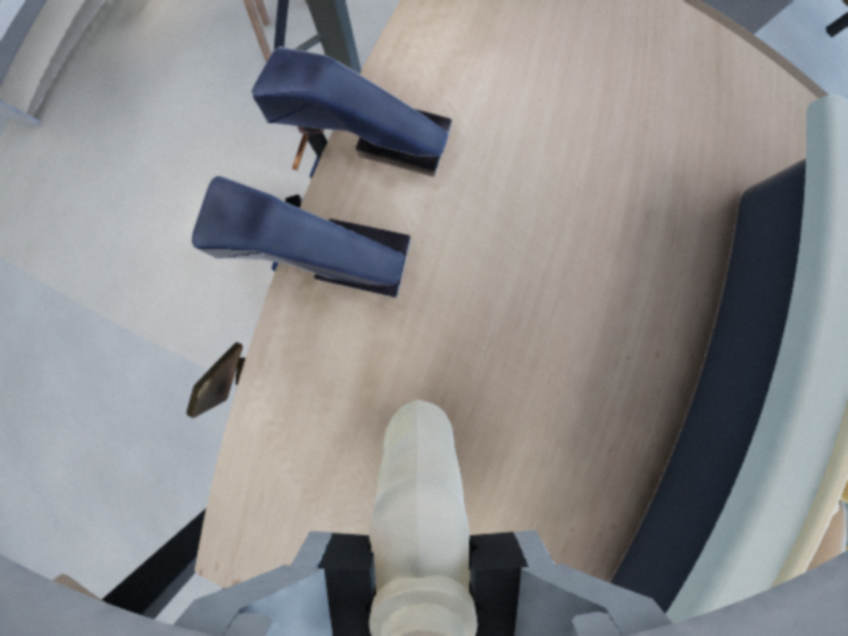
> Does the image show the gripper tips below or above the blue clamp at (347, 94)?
below
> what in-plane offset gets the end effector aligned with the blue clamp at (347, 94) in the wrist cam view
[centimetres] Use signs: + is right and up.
(-2.5, +12.7)
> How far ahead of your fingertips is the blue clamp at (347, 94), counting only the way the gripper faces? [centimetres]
4.1
